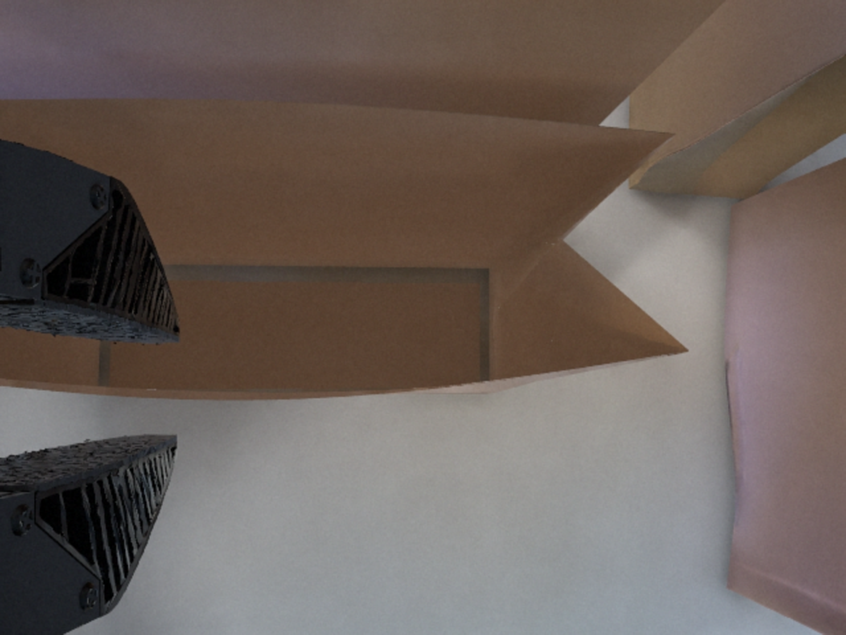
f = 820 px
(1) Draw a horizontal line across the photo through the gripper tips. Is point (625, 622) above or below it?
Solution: Below
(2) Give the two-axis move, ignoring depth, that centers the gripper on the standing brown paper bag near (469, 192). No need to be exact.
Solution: 0.07 metres to the right, 0.06 metres up
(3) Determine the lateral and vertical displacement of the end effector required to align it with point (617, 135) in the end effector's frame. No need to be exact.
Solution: 0.11 metres to the right, 0.06 metres up
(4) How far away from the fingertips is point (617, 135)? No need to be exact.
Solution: Roughly 0.13 metres
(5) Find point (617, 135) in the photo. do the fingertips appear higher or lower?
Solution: Lower
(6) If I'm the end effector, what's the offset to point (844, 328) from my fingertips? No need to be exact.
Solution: 0.22 metres to the right, 0.02 metres up, 0.21 metres forward
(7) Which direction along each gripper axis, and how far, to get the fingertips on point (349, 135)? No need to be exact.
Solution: 0.04 metres to the right, 0.07 metres up, 0.02 metres forward
